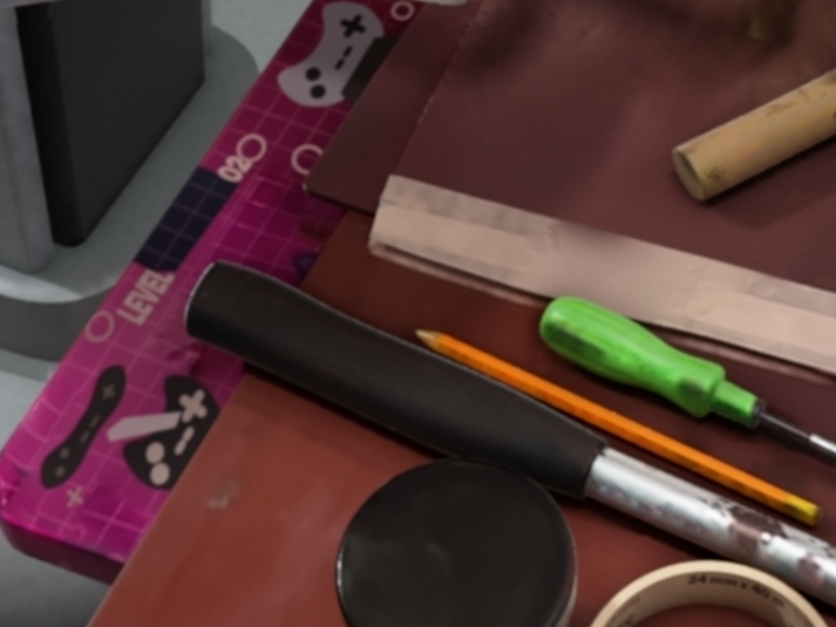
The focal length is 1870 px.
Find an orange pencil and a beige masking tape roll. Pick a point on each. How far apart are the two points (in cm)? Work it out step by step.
Orange pencil: pixel (756, 491), depth ≈ 66.4 cm
Beige masking tape roll: pixel (807, 624), depth ≈ 61.8 cm
Offset across the image ≈ 3.7 cm
Depth offset = 66.4 − 61.8 = 4.6 cm
Total distance = √(offset across the image² + depth offset²) = √(3.7² + 4.6²) = 5.9 cm
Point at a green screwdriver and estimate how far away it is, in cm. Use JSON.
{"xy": [569, 335], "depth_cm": 68.6}
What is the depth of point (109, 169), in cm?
112.4
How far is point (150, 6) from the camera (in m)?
1.080
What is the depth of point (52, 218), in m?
1.111
